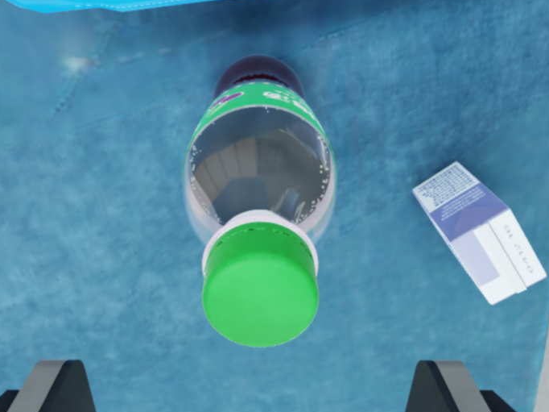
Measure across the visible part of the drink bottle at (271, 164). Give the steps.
Actual size ≈ 5.6 cm
Opposite edges: (182, 166), (335, 164)
Size in pixels = √((335 - 182)² + (166 - 164)²) = 153 px
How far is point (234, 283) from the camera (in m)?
0.11
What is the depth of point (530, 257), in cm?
28.7
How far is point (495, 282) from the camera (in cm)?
29.7
